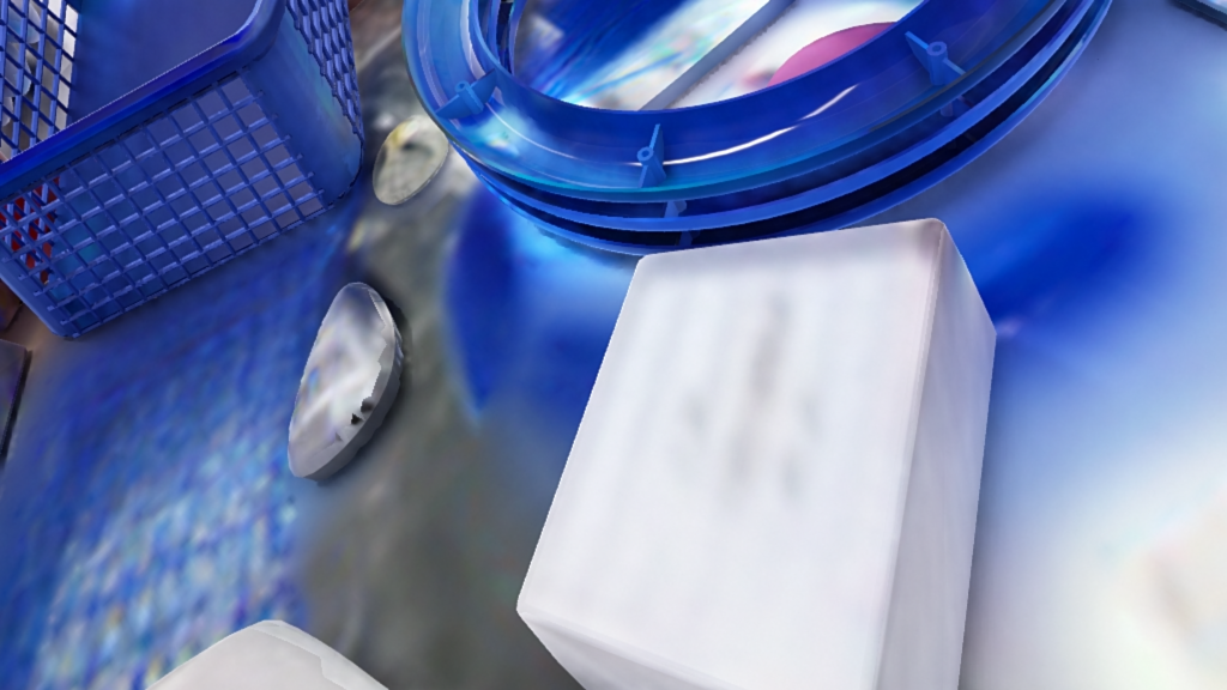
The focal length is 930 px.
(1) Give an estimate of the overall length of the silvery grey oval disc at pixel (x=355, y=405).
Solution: About 85 millimeters, I think.
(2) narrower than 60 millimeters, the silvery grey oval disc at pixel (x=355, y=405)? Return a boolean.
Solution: true
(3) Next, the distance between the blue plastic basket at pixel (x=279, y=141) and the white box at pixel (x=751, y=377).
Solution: Roughly 270 millimeters in a straight line.
